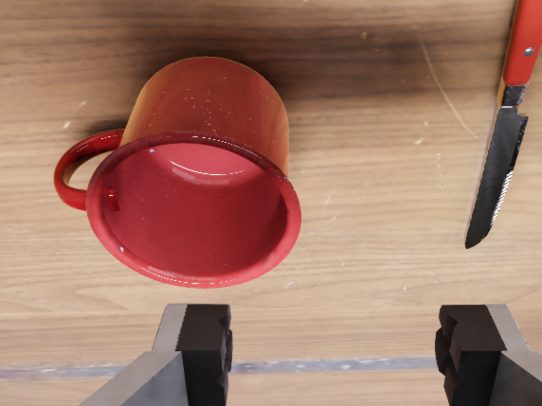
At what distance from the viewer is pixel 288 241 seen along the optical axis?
0.250 meters

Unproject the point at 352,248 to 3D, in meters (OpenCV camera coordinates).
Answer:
(0.054, 0.030, 0.367)

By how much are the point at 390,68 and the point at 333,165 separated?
6.8 centimetres

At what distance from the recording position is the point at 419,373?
0.468 m

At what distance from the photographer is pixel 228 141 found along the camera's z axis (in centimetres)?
21.4

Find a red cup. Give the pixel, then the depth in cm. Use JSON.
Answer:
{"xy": [198, 150], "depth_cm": 31.3}

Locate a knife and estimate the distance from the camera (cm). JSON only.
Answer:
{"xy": [525, 49], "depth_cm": 25.7}

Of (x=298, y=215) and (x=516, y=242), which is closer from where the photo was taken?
(x=298, y=215)

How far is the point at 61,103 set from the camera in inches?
11.72

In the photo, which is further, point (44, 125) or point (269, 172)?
point (44, 125)

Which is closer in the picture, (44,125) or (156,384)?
(156,384)

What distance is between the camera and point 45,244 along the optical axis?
1.216 feet

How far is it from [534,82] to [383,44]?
85mm

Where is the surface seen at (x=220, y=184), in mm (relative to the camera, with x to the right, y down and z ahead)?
(-29, -11, 323)

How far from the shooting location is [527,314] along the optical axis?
41.2 cm

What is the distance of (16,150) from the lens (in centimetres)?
31.9

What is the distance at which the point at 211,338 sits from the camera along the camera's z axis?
119 mm

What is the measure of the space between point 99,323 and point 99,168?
236mm

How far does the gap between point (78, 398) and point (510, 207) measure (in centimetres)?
39.7
